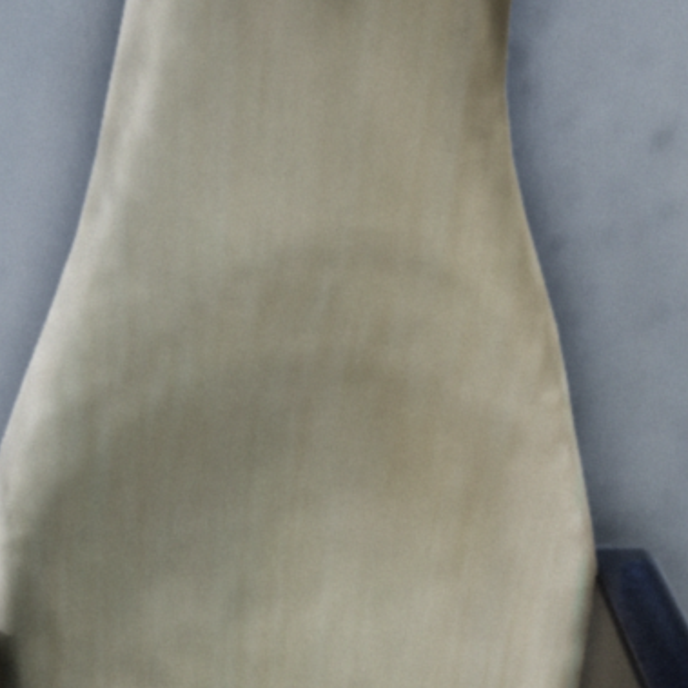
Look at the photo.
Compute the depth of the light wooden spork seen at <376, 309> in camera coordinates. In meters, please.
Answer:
0.105 meters
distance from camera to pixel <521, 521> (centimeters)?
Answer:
11.9 centimeters
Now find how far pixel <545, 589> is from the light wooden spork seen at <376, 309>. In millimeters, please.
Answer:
36 millimeters
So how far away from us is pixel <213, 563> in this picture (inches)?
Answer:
4.6 inches
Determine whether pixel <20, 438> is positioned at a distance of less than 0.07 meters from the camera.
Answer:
No
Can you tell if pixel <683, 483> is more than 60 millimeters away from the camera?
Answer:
Yes
